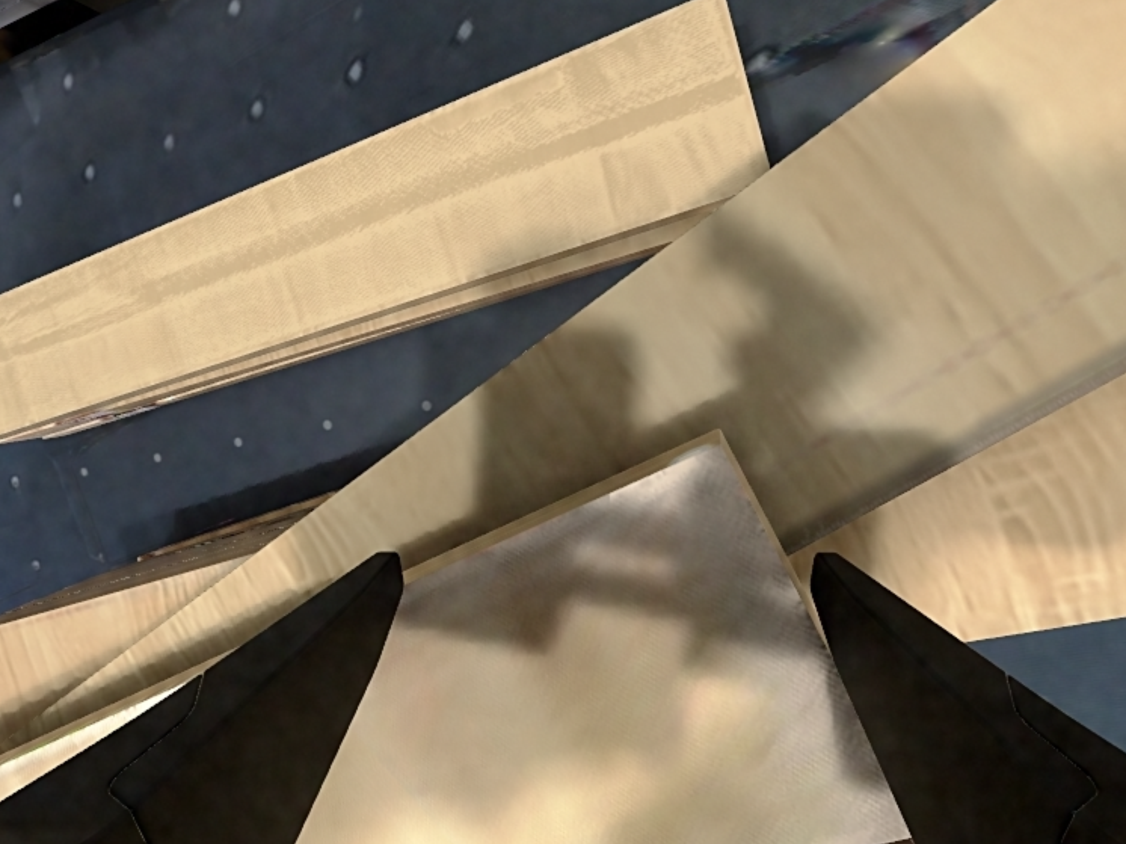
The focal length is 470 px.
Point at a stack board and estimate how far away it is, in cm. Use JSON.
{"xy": [581, 264], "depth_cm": 24.3}
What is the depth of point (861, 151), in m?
0.117
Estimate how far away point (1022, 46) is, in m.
0.109
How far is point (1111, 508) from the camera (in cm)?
13.8
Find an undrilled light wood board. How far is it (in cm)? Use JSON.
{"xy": [414, 183], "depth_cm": 24.2}
